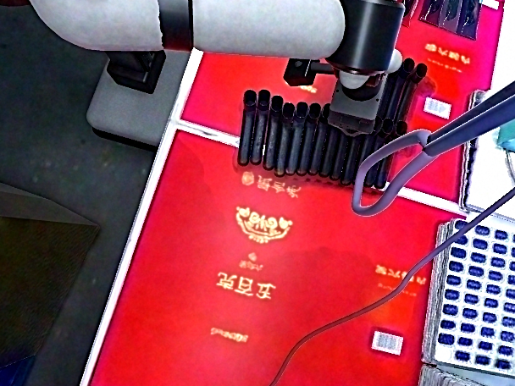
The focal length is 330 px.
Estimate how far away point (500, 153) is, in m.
0.705
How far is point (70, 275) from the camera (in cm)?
118.8
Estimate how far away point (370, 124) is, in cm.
46.7
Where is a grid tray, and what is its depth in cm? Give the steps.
Pixel: (481, 280)
Edge pixels: (489, 371), (510, 231)
Apparent size = √((510 - 489)² + (371 - 231)²) = 142 px
True size ≈ 26.6 cm
Depth = focal length · true size / apparent size = 330 · 26.6 / 142 = 61.8 cm
